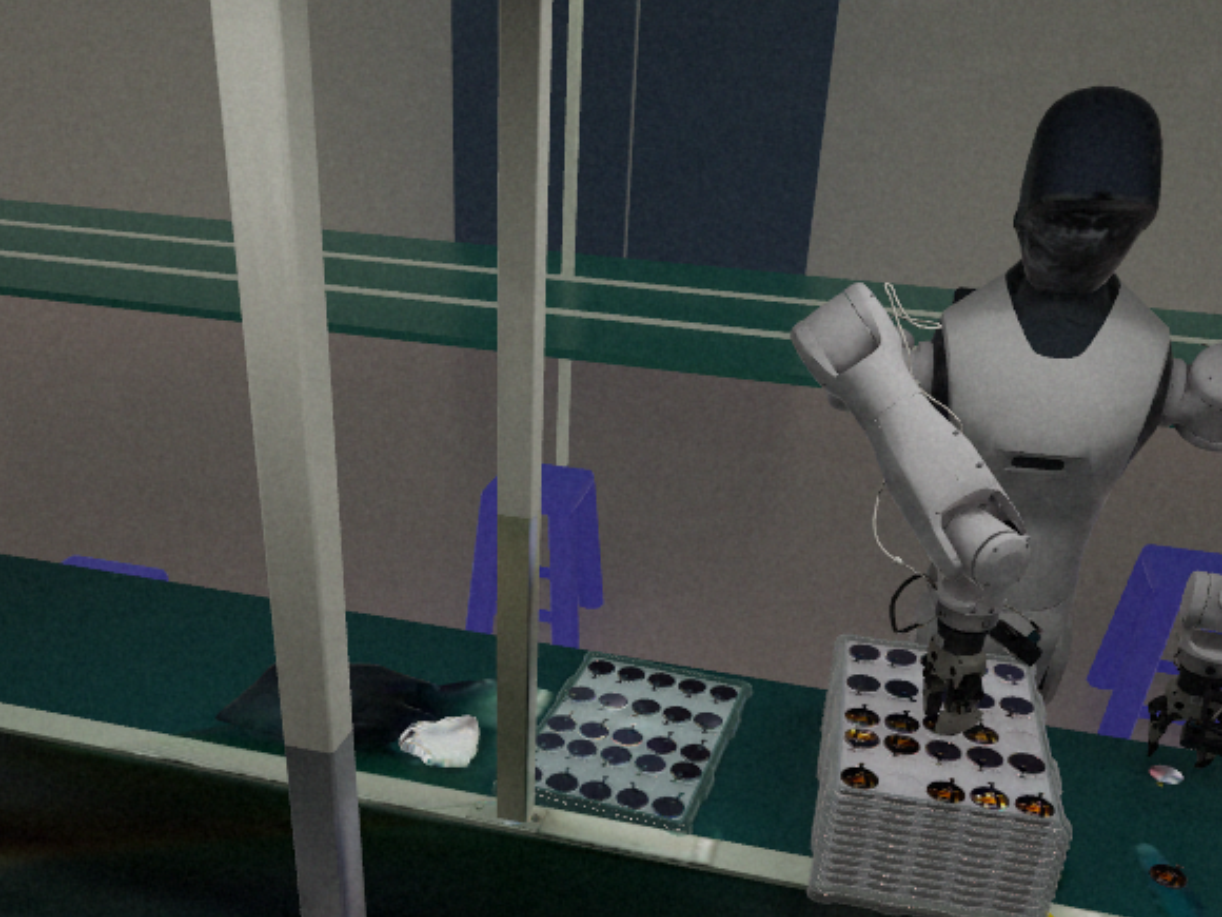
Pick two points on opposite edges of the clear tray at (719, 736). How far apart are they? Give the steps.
Actual size ~ 27.4 cm
Opposite edges: (541, 720), (720, 760)
Apparent size = sqrt((720 - 541)**2 + (760 - 720)**2) = 183 px
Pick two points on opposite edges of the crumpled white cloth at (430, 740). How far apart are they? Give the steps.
Actual size ~ 11.2 cm
Opposite edges: (400, 740), (477, 740)
Apparent size = 477 - 400 = 77 px
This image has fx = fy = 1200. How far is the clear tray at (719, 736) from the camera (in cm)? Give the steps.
Depth = focal length * actual size / apparent size = 1200 * 27.4 / 183 = 179.7 cm
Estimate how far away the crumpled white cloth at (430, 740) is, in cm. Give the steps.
Depth = focal length * actual size / apparent size = 1200 * 11.2 / 77 = 174.5 cm
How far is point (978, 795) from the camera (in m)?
1.429
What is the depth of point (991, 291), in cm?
167.8
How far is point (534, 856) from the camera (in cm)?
154.9
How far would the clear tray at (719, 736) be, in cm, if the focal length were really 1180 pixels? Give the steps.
Depth = focal length * actual size / apparent size = 1180 * 27.4 / 183 = 176.7 cm
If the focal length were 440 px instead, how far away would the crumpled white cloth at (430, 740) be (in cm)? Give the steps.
Depth = focal length * actual size / apparent size = 440 * 11.2 / 77 = 64.0 cm
